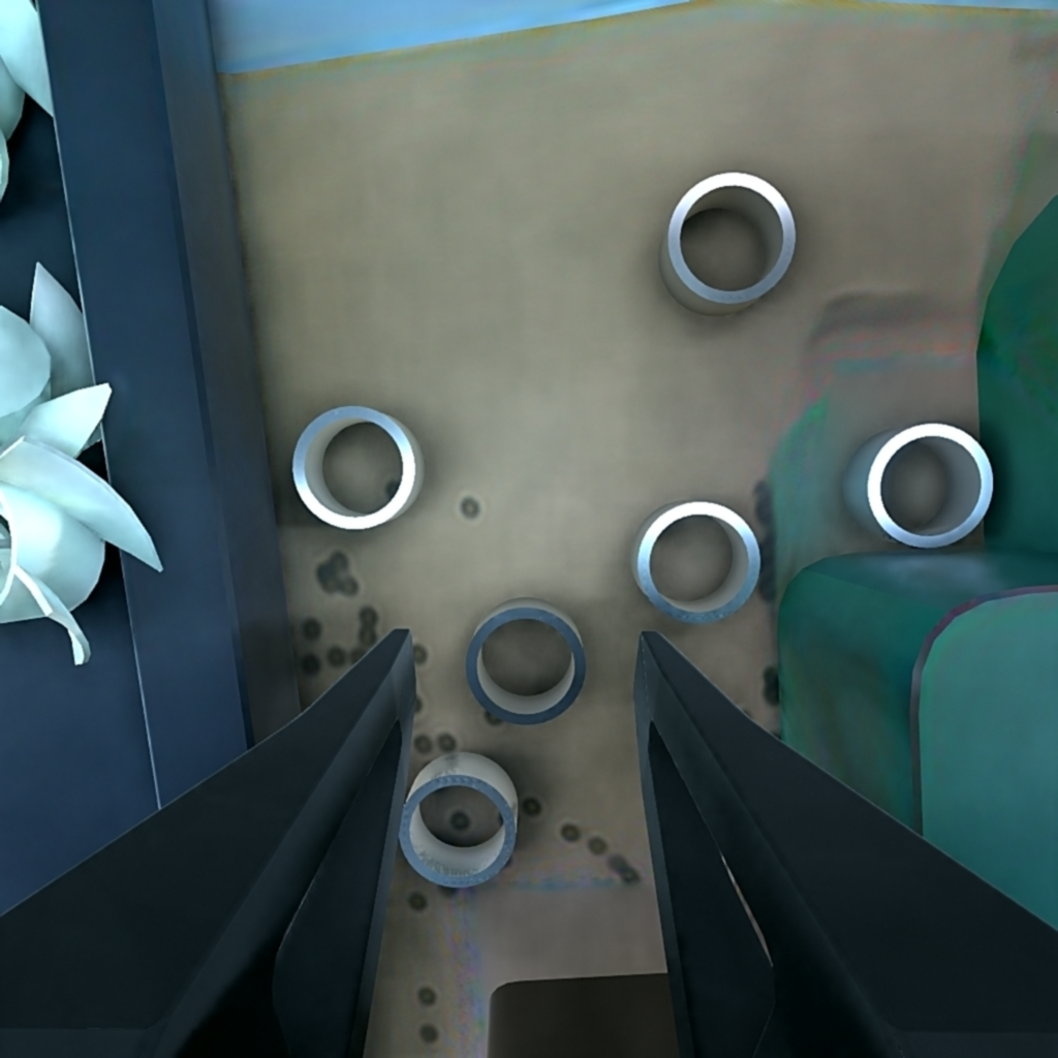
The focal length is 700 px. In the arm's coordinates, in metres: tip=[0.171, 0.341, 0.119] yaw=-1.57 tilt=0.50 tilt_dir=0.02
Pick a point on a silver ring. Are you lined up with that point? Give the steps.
Silver ring: pixel (545, 706)
Spot straight below the gripper: (526, 624)
Offset right in the image ≈ 0.004 m
Offset up in the image ≈ -0.015 m
Image right, in the arm's axes = (cos(yaw), sin(yaw)) = (cos(-1.57), sin(-1.57)) = (0.001, -1.000)
Image up, in the arm's axes = (-sin(yaw), cos(yaw)) = (1.000, 0.001)
Move = offset right × image right + offset up × image up = 0.004 × (0.001, -1.000) + (-0.015) × (1.000, 0.001) = (-0.015, -0.004) m
New position = tip + move = (0.171, 0.341) + (-0.015, -0.004) = (0.156, 0.337) m
Length of the move = √((-0.015)² + (-0.004)²) = 0.016 m
Lined up (within 0.02 m)? 0.016 < 0.02, so yes
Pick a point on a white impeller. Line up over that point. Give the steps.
White impeller: pixel (72, 535)
Spot straight below the gripper: (526, 624)
Offset right in the image ≈ -0.073 m
Offset up in the image ≈ 0.020 m
Image right, in the arm's axes = (cos(yaw), sin(yaw)) = (cos(-1.57), sin(-1.57)) = (0.001, -1.000)
Image up, in the arm's axes = (-sin(yaw), cos(yaw)) = (1.000, 0.001)
Move = offset right × image right + offset up × image up = -0.073 × (0.001, -1.000) + 0.020 × (1.000, 0.001) = (0.020, 0.073) m
New position = tip + move = (0.171, 0.341) + (0.020, 0.073) = (0.191, 0.414) m
Length of the move = √(0.020² + 0.073²) = 0.076 m
Lined up before moving (within 0.02 m)? 0.076 ≥ 0.02, so no
